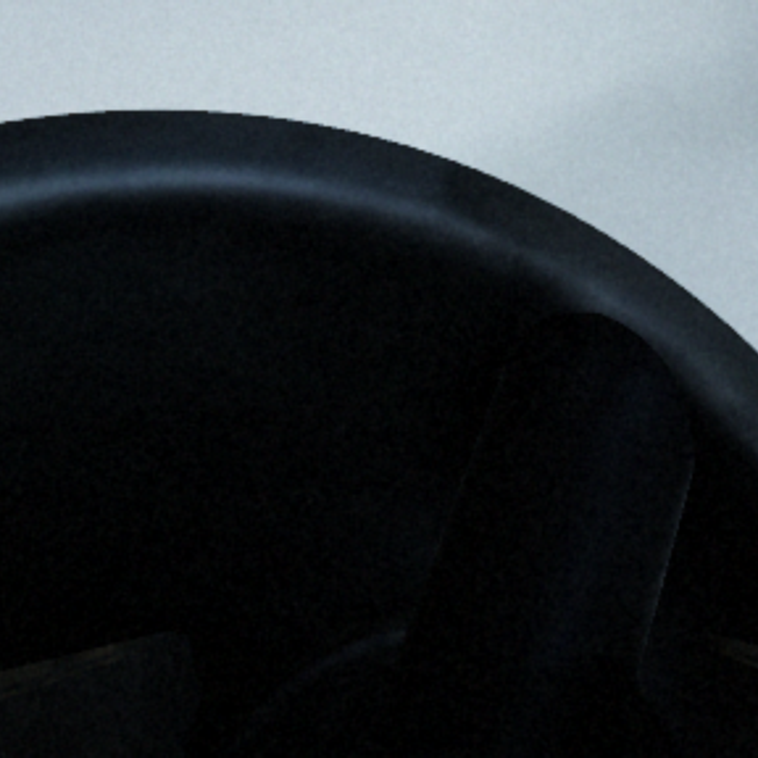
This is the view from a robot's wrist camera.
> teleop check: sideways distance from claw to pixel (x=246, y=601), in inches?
1.7 inches left
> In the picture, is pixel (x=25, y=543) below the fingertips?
no
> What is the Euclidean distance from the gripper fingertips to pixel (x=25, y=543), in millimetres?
roughly 74 millimetres
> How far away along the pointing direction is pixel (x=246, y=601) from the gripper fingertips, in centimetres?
roughly 7.0 centimetres
